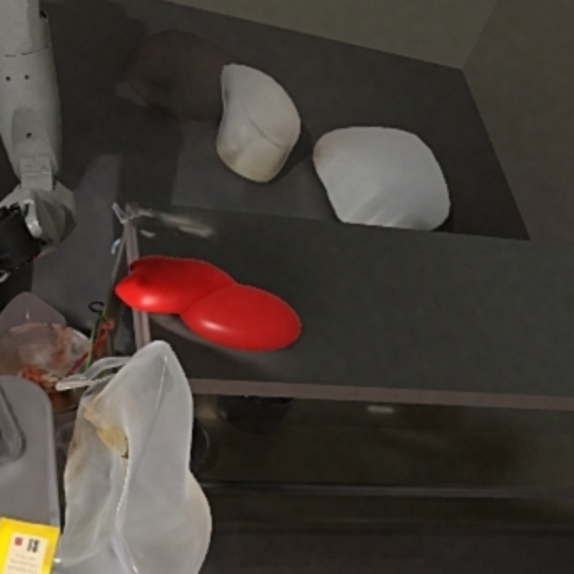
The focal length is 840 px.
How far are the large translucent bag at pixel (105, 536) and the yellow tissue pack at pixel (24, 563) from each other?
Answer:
roughly 0.12 meters
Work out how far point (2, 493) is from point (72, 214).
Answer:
roughly 0.47 meters
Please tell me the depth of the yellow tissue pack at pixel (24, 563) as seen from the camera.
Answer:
roughly 1.16 meters
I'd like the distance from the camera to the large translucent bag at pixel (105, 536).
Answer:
roughly 1.17 meters
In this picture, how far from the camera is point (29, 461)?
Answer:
roughly 1.33 meters
